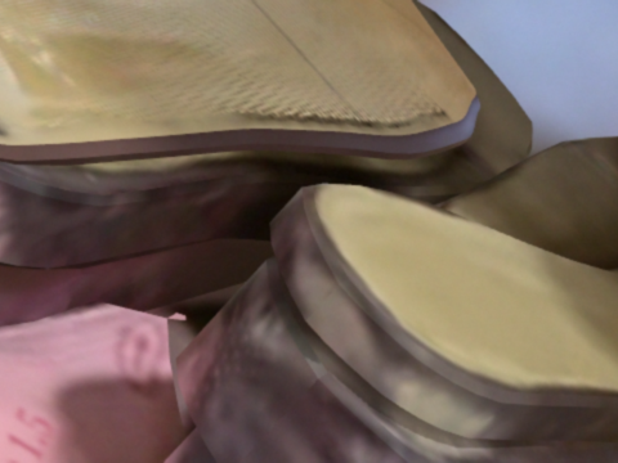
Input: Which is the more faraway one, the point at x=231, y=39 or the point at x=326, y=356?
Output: the point at x=231, y=39
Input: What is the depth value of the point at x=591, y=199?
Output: about 731 mm
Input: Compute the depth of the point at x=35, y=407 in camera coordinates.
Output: about 645 mm
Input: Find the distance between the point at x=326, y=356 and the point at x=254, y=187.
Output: about 108 mm
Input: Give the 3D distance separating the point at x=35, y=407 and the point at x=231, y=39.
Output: about 109 mm
